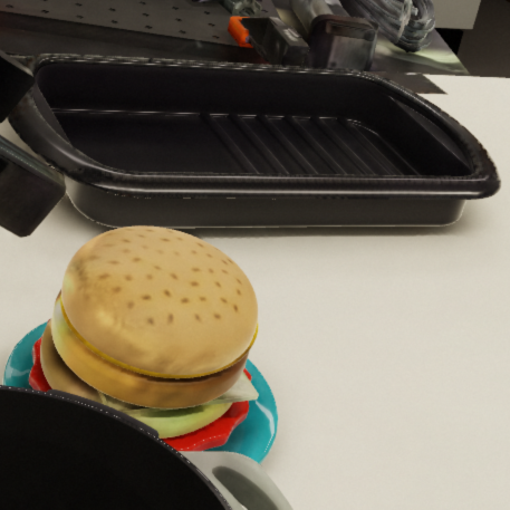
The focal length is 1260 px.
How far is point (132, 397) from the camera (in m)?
0.40
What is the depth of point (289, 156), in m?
0.68
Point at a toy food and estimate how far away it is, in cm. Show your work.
Position in the image: (152, 281)
Opposite edges: (63, 276), (256, 324)
Apparent span = √((256 - 63)² + (324 - 276)²) = 199 px
Real span ≈ 6.5 cm
Depth = focal length · real span / apparent span = 1260 · 6.5 / 199 = 41.2 cm
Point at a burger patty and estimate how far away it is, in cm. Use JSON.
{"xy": [86, 365], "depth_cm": 40.6}
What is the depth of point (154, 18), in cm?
94.6
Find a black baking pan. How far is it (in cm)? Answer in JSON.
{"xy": [298, 119], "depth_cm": 73.0}
